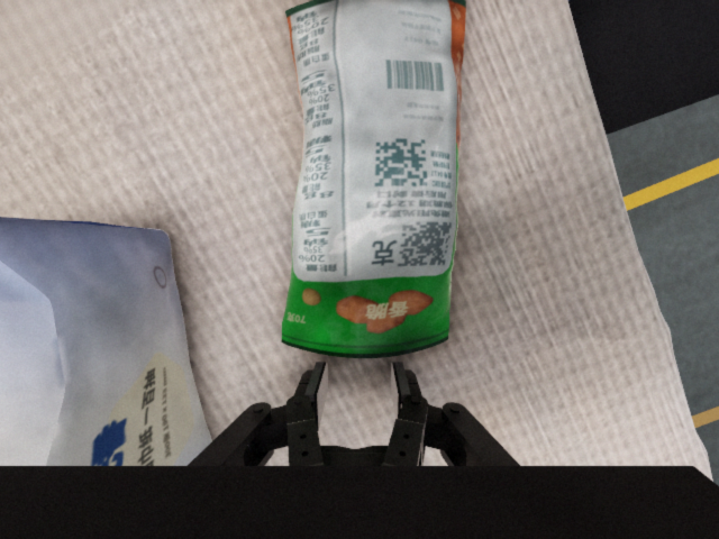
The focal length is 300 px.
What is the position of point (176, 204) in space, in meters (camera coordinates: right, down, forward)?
(-0.111, -0.039, 0.188)

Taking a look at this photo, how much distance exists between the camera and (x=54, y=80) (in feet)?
0.585

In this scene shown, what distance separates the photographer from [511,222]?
0.188 meters

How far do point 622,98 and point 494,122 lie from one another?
0.229m

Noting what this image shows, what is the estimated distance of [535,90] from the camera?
17.6cm

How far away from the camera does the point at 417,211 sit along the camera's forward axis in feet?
0.495

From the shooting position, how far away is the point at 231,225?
190 millimetres

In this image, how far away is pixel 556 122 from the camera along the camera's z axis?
0.585 feet

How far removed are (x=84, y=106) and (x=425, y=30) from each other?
196 mm

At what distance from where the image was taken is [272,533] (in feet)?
0.098

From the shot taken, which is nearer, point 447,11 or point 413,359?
point 447,11

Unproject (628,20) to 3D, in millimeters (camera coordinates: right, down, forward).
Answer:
(236, -218, 259)

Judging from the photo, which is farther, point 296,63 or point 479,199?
point 479,199

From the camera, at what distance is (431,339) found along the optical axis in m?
0.188

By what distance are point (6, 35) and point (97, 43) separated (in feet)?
0.163

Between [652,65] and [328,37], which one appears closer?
[328,37]

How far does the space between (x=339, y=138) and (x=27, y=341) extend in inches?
5.90
